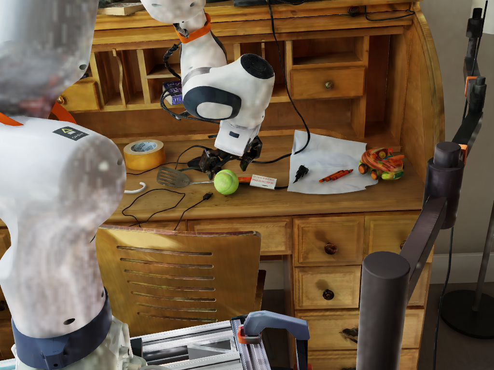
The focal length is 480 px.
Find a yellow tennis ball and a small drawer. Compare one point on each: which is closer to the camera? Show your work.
Yellow tennis ball: at (222, 183), depth ≈ 118.2 cm
Small drawer: at (318, 85), depth ≈ 136.2 cm
Depths: 118.2 < 136.2
Closer: yellow tennis ball
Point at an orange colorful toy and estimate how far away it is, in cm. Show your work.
Location: (384, 165)
Edges: (358, 164), (403, 164)
Span in pixels = 403 - 358 = 45 px
Real span ≈ 11.8 cm
Distance = focal length * real span / span in pixels = 480 * 11.8 / 45 = 125.9 cm
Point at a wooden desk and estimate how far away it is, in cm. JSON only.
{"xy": [329, 21], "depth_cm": 124.7}
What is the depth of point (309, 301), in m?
1.291
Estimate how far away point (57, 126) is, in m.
0.462
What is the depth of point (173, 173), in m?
1.351
